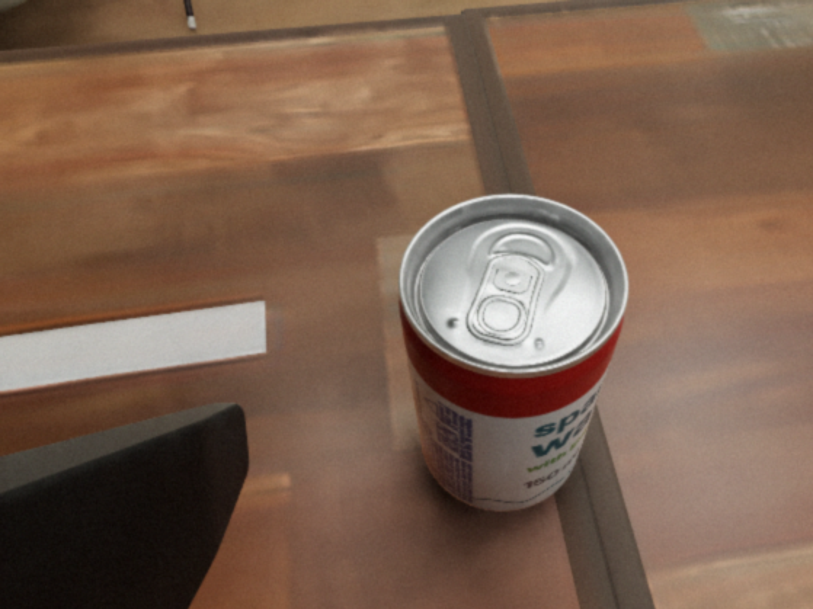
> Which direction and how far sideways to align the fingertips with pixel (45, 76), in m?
0.228 m to the left
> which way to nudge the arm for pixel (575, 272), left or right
Right
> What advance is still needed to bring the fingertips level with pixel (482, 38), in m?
Approx. 0.294 m
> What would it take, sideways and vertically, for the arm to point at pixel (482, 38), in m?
0.003 m to the left / 0.108 m up
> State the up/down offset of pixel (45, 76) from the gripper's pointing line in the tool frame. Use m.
0.085 m up
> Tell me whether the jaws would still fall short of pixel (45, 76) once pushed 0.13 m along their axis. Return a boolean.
True
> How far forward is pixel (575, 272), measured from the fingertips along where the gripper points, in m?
Approx. 0.060 m
